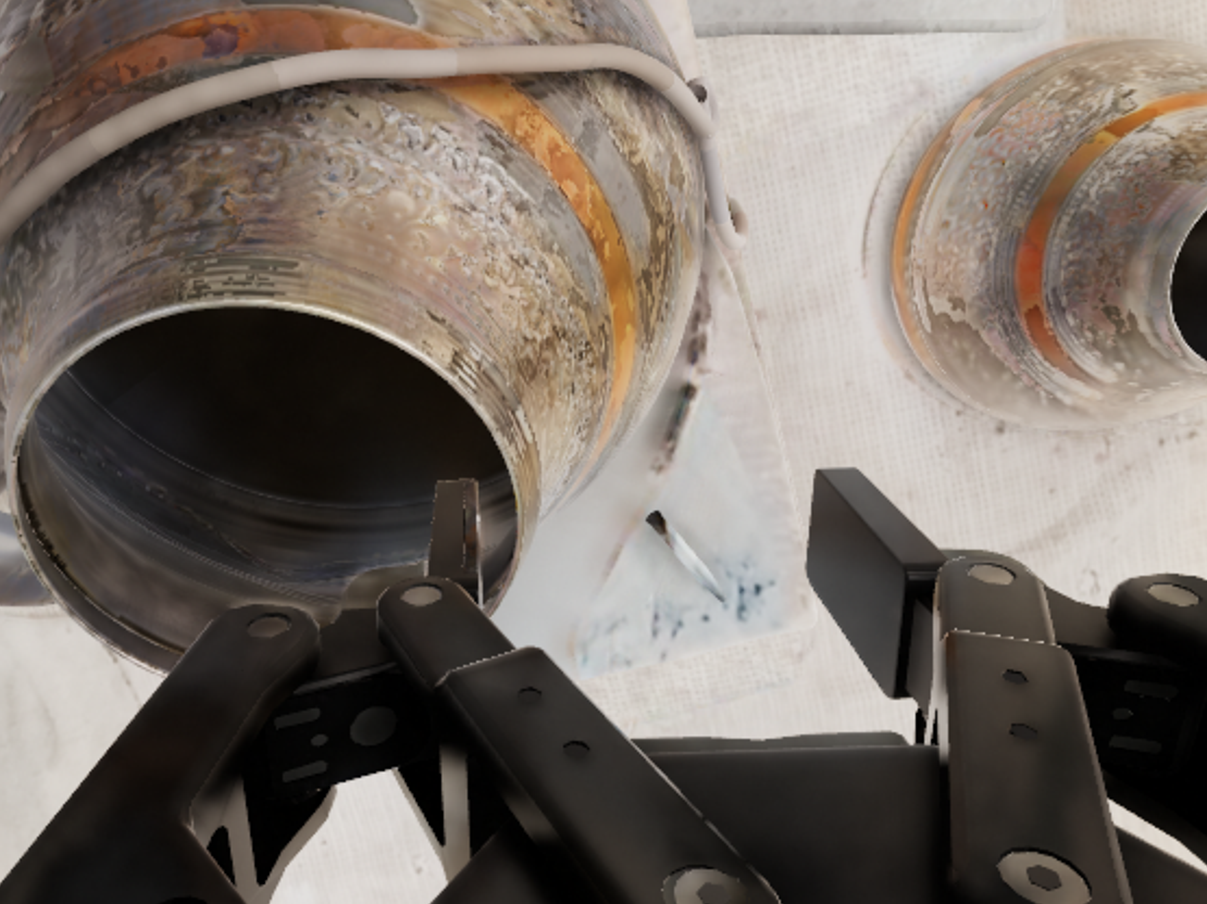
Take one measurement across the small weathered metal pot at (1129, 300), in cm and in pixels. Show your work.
Physical span ≈ 23.3 cm
Edges: (1061, 45), (1193, 405)
Span in pixels = √((1193 - 1061)² + (405 - 45)²) = 383 px
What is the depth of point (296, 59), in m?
0.20
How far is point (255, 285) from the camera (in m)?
0.18
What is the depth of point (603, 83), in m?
0.25
